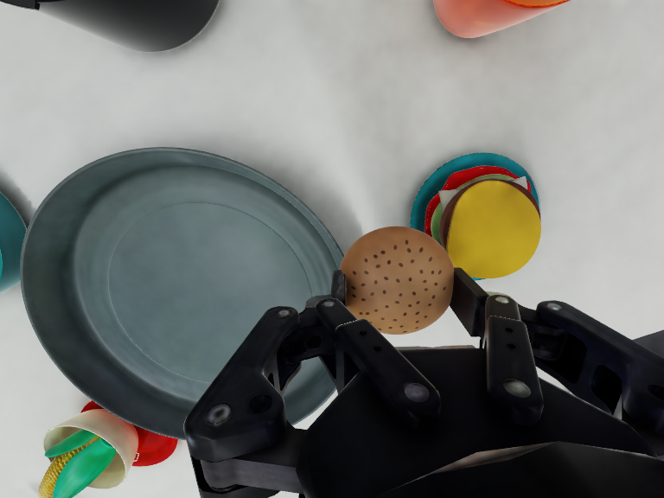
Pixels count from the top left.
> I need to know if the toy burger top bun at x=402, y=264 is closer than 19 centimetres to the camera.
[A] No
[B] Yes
[B] Yes
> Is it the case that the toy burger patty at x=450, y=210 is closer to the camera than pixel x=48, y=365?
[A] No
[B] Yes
[B] Yes
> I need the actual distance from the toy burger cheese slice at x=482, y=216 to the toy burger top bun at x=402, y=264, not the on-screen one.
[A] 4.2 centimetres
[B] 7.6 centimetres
[B] 7.6 centimetres
